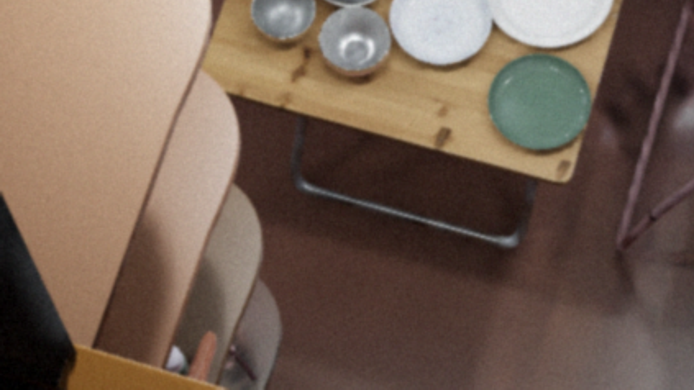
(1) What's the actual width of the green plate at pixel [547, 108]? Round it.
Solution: 0.2 meters
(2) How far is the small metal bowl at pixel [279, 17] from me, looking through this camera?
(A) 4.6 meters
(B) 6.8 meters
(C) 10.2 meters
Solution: A
